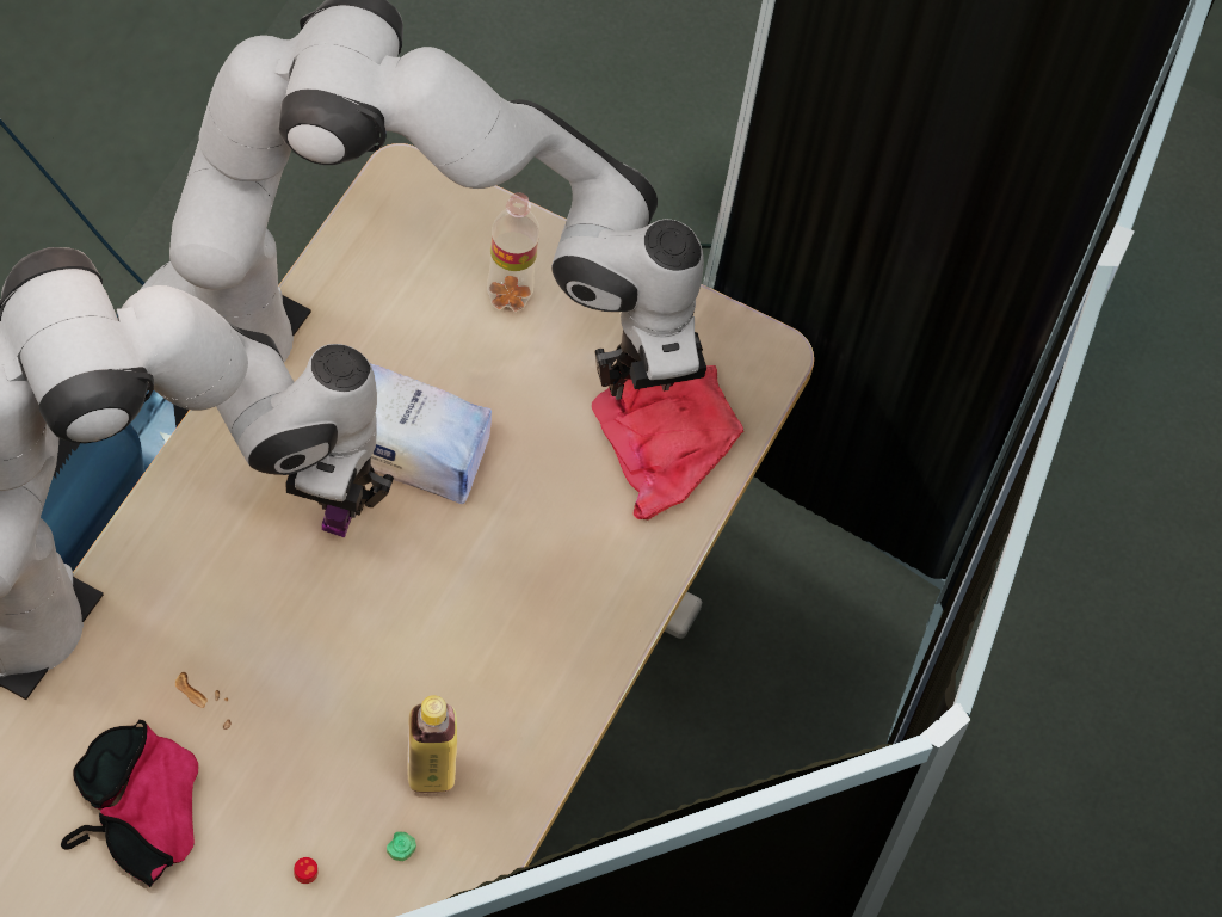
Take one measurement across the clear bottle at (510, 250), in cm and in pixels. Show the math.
True size ≈ 6.2 cm
Opposite edges: (490, 249), (536, 253)
Apparent size = √((536 − 490)² + (253 − 249)²) = 46 px
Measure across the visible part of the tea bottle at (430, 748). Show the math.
True size ≈ 5.8 cm
Opposite edges: (408, 748), (457, 748)
Apparent size = 457 − 408 = 49 px
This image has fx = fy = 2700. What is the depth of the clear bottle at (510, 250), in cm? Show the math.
Distance from the camera = focal length × true size / apparent size = 2700 × 6.2 / 46 = 363.9 cm
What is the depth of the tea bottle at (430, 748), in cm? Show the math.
Distance from the camera = focal length × true size / apparent size = 2700 × 5.8 / 49 = 319.6 cm
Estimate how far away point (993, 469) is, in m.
3.71
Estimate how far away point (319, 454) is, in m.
3.21
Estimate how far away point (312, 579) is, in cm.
347.3
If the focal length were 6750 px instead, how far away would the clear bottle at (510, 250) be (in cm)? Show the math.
Distance from the camera = focal length × true size / apparent size = 6750 × 6.2 / 46 = 909.8 cm
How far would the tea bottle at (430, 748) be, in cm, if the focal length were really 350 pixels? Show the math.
Distance from the camera = focal length × true size / apparent size = 350 × 5.8 / 49 = 41.4 cm
